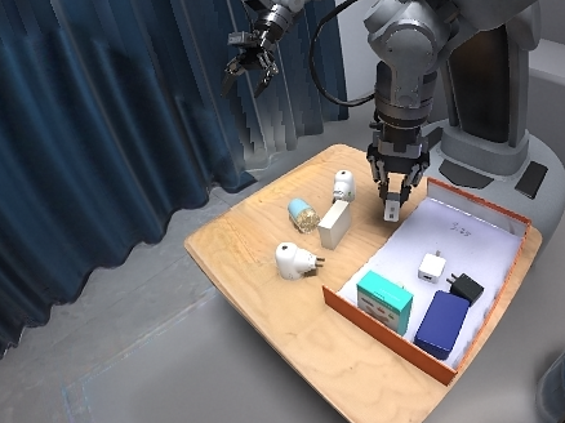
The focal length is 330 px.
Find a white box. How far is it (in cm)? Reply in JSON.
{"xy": [333, 230], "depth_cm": 52.8}
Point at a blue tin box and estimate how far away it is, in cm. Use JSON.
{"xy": [439, 324], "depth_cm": 36.7}
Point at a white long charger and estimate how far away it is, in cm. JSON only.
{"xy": [388, 214], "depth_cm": 50.8}
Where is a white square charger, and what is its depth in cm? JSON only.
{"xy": [430, 262], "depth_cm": 45.2}
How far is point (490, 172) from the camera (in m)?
0.710
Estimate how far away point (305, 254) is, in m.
0.500
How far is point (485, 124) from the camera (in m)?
0.667
